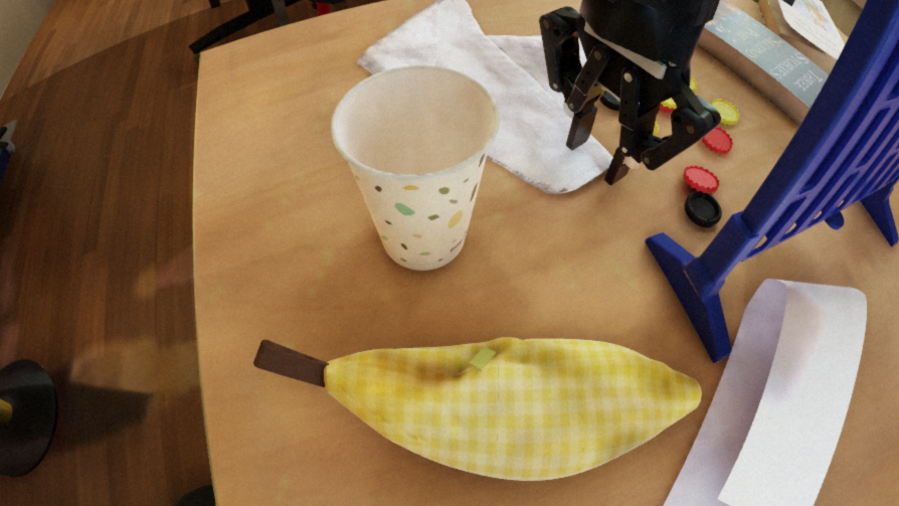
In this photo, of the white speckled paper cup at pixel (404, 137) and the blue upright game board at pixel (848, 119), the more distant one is the white speckled paper cup.
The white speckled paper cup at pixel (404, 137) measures 80 mm across.
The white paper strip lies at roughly 185 mm from the camera.
